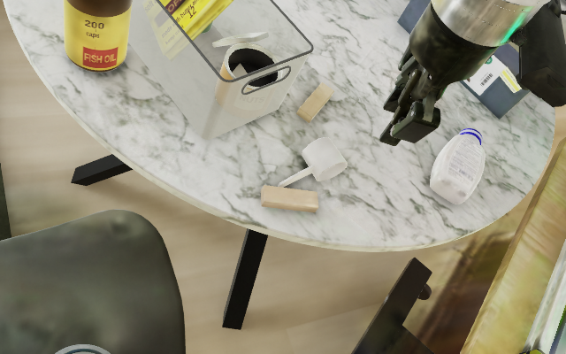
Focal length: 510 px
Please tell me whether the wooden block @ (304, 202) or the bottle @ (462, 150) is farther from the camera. bottle
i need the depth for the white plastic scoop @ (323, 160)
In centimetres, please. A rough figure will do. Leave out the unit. 69
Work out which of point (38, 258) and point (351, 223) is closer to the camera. point (351, 223)
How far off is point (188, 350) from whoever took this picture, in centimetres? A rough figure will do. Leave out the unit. 127
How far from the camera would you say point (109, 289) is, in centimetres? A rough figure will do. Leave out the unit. 82
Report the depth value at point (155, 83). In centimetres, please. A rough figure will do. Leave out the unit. 72
